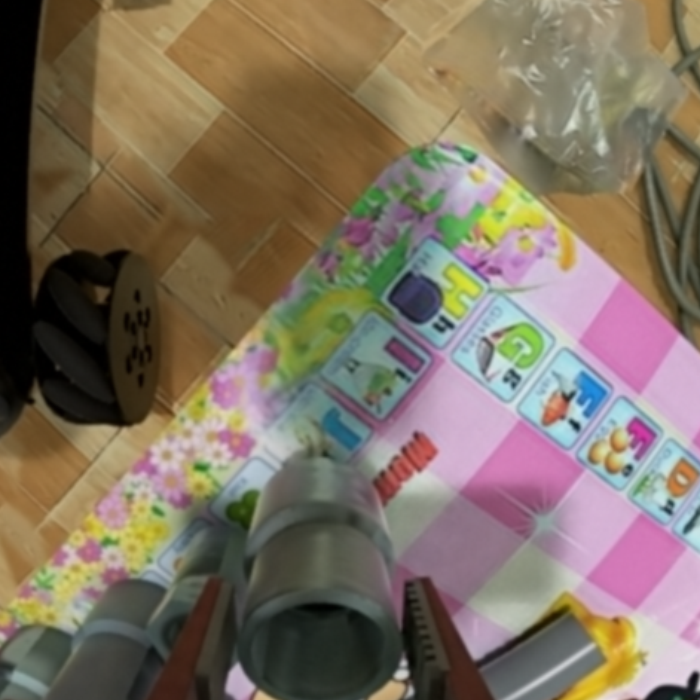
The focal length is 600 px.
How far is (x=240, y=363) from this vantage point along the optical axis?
9.36 inches

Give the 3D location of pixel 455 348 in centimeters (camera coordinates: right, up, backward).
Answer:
(4.3, 0.0, -24.2)

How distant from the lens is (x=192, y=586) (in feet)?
0.637

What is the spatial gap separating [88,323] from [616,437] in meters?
0.342

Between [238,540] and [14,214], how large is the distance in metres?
0.323

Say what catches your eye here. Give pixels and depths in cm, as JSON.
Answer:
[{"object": "large gray coupling", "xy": [296, 559], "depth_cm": 14.2}, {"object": "clear plastic bag", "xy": [587, 92], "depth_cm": 38.7}, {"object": "gray pipe", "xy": [565, 653], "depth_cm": 23.5}]

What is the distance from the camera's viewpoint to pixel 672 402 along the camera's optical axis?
9.94 inches

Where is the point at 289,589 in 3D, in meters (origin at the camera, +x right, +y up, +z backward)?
(-0.013, -0.055, -0.128)

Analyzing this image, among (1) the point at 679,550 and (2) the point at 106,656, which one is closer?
(2) the point at 106,656

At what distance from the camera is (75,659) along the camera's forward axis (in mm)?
192

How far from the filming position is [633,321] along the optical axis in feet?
0.805

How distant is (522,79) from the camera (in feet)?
1.220

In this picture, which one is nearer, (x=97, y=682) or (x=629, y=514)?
(x=97, y=682)

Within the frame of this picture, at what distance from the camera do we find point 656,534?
26.2cm

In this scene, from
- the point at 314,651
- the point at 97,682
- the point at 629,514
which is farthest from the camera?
the point at 629,514

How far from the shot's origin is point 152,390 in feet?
1.681

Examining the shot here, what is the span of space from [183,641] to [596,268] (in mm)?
210

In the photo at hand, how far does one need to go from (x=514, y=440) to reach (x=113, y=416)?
0.318m
